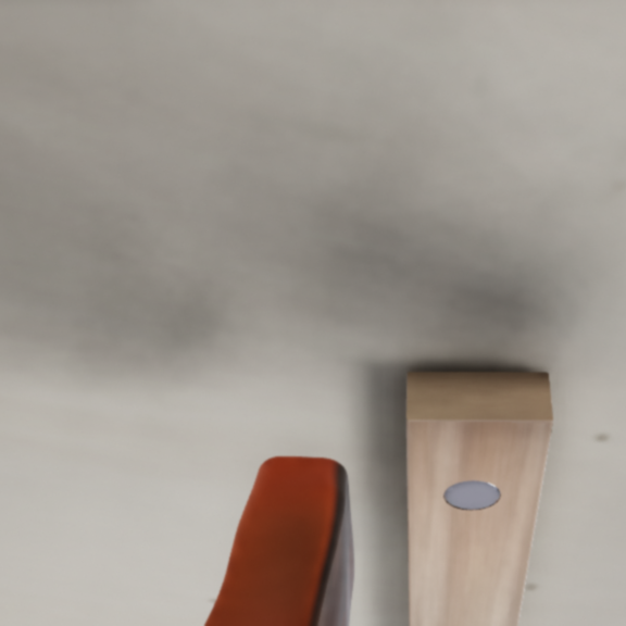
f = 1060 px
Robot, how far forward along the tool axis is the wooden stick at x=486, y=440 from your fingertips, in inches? 0.8 in
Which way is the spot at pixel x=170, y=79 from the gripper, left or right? left
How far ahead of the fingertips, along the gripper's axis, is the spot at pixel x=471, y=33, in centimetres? 1.2 cm
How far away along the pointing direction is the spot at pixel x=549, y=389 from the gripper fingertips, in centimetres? 2.3 cm
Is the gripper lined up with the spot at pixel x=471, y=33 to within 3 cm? no
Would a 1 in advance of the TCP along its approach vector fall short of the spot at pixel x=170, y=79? no
